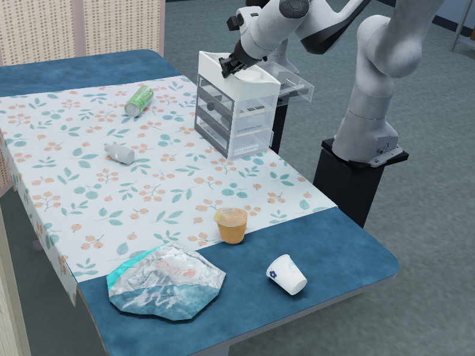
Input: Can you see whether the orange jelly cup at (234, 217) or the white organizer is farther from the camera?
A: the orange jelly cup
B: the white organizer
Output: B
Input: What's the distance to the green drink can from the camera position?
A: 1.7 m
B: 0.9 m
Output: A
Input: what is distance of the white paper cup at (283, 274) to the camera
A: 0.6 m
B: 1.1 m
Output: B
